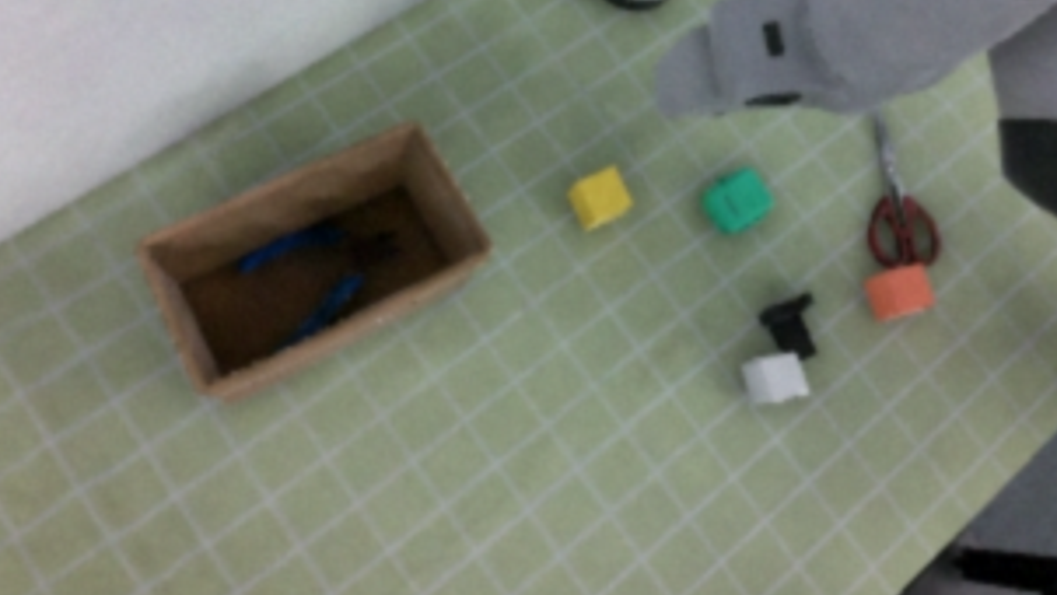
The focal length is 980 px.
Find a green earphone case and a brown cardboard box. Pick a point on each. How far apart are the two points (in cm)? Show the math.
Green earphone case: at (726, 197), depth ≈ 79.6 cm
Brown cardboard box: at (218, 355), depth ≈ 69.6 cm
Gap across the image ≈ 39.6 cm
Depth gap = 79.6 - 69.6 = 10.0 cm
Total distance = sqrt(gap across the image^2 + depth gap^2) = sqrt(39.6^2 + 10.0^2) = 40.8 cm
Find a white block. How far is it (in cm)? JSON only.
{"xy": [782, 372], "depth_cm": 74.8}
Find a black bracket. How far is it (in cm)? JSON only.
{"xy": [785, 313], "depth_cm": 78.2}
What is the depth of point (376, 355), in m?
0.724
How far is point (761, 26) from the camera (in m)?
0.577
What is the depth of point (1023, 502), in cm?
158.5
